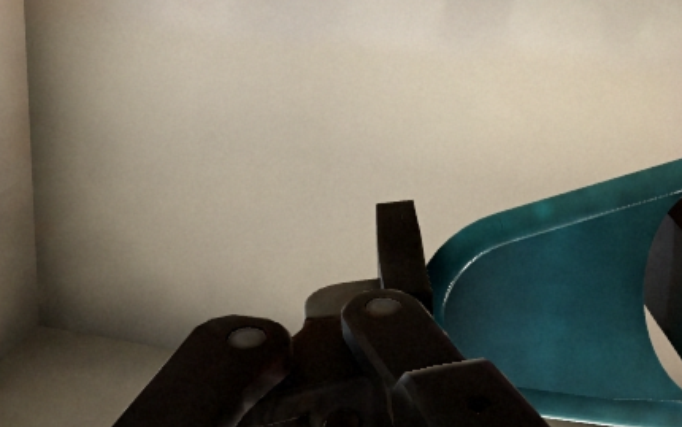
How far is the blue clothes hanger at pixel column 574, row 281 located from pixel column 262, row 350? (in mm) 62 mm.
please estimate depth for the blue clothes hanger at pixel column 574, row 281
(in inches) 6.0 in.
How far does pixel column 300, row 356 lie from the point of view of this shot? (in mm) 124 mm.
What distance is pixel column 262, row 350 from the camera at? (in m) 0.116 m.
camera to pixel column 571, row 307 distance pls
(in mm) 155 mm.
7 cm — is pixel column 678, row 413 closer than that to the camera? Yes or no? No.
